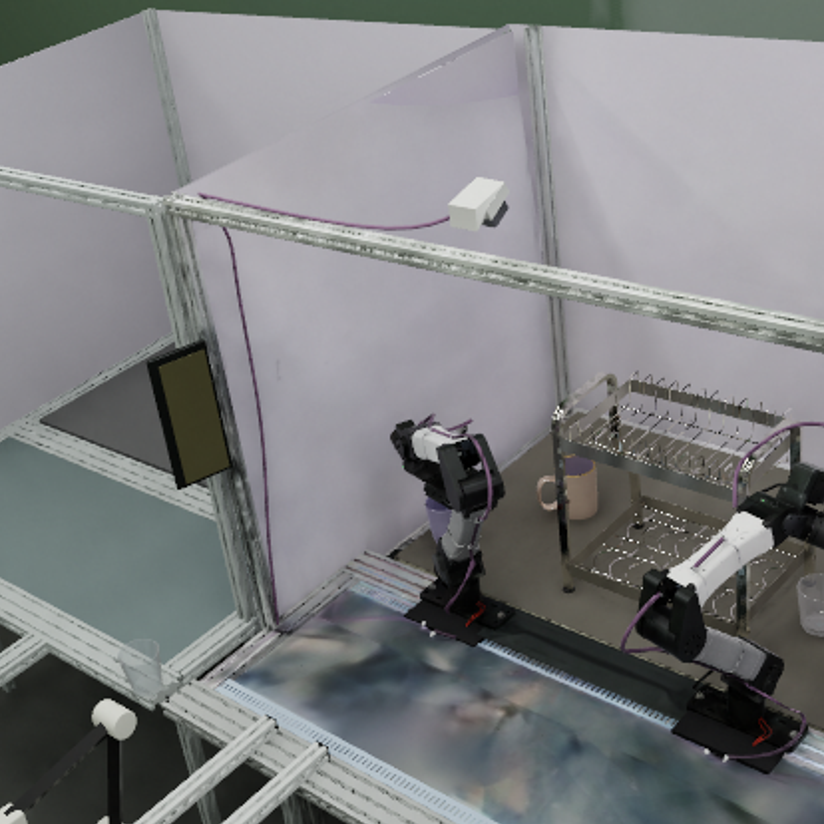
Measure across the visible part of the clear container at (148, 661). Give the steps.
Actual span ≈ 11.2 cm
Edges: (137, 639), (142, 696)
Span in pixels = √((142 − 137)² + (696 − 639)²) = 57 px
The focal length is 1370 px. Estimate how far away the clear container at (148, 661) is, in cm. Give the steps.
Distance from the camera = focal length × actual span / span in pixels = 1370 × 11.2 / 57 = 269.2 cm
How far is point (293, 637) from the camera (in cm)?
279.3
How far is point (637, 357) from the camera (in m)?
3.21
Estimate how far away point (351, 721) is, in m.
2.55
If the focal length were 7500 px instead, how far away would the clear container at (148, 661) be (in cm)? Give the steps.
Distance from the camera = focal length × actual span / span in pixels = 7500 × 11.2 / 57 = 1473.7 cm
